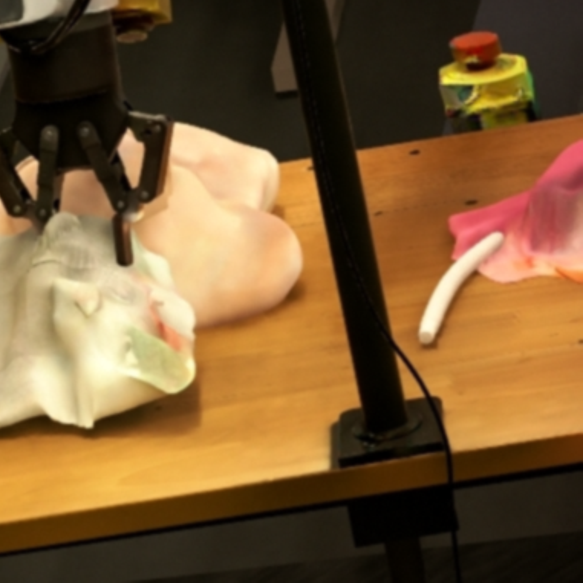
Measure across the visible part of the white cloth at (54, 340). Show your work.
True span ≈ 14.0 cm
Opposite edges: (45, 226), (62, 423)
Apparent span = √((62 - 45)² + (423 - 226)²) = 198 px
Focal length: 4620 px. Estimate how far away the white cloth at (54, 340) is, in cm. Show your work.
Distance = focal length × true span / apparent span = 4620 × 14.0 / 198 = 326.7 cm
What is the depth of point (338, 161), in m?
2.977
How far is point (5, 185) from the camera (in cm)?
321.6
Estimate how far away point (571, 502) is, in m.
4.997
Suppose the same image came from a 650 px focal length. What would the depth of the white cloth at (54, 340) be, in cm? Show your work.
Distance = focal length × true span / apparent span = 650 × 14.0 / 198 = 46.0 cm
